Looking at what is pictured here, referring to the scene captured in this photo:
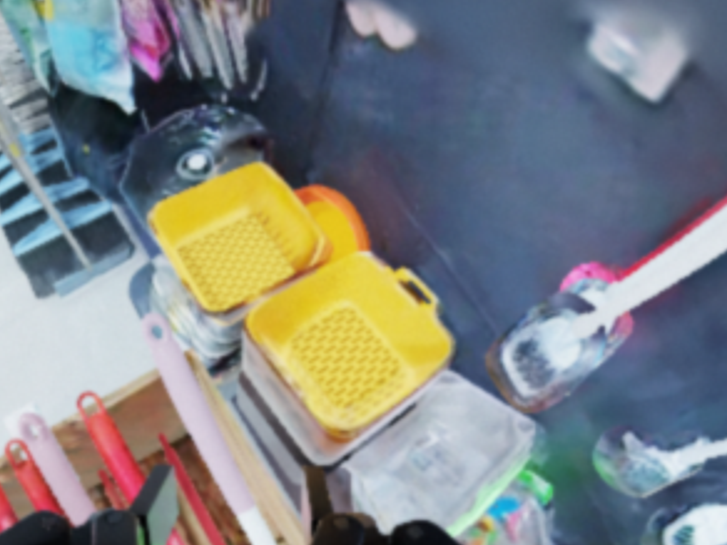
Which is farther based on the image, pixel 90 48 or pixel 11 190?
pixel 11 190

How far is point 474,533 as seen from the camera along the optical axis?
60.9cm

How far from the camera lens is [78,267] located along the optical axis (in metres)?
0.964

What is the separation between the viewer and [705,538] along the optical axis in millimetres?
335

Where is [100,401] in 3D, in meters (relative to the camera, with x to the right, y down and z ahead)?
(-0.173, 0.083, 0.248)

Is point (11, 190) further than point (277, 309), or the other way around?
point (11, 190)

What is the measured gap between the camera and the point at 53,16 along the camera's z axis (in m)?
0.605

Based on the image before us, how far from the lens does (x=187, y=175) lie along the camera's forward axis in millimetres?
780

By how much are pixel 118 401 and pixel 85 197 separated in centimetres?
90.2

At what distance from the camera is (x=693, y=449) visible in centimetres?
34.3

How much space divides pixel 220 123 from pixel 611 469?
86.5 cm

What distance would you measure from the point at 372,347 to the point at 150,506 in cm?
52.6

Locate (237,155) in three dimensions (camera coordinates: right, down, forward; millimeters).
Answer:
(-205, -205, 724)

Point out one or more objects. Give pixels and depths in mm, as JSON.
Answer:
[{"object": "yellow basket", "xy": [367, 354], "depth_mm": 613}, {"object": "blue-grey handled brush", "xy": [551, 364], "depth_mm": 371}]

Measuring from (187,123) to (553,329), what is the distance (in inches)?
30.67

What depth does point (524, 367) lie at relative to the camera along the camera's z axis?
0.389 meters

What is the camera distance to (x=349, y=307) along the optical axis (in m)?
0.654

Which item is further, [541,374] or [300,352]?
[300,352]
